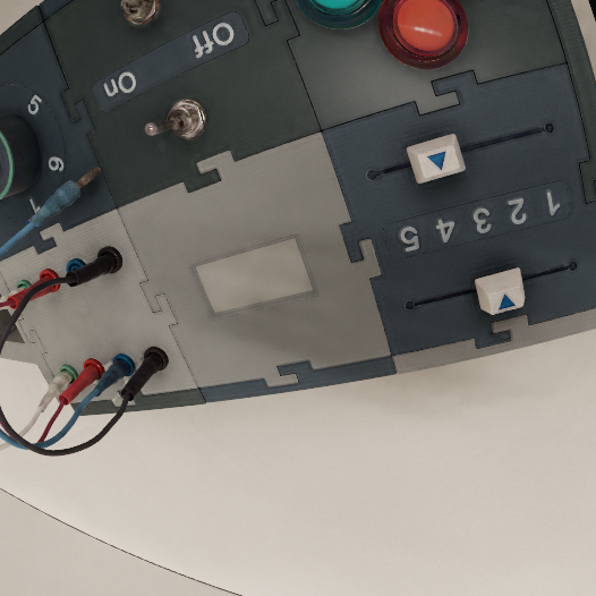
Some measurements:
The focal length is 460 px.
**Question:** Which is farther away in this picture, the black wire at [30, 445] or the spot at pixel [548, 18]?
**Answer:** black wire at [30, 445]

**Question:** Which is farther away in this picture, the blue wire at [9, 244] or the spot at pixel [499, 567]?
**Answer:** spot at pixel [499, 567]

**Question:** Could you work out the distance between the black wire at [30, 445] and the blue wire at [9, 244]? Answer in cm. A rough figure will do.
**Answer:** 8

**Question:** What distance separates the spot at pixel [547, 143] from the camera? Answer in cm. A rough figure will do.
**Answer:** 15

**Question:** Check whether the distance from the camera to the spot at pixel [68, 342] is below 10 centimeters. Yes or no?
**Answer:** no

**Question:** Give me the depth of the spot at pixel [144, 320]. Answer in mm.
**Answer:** 222

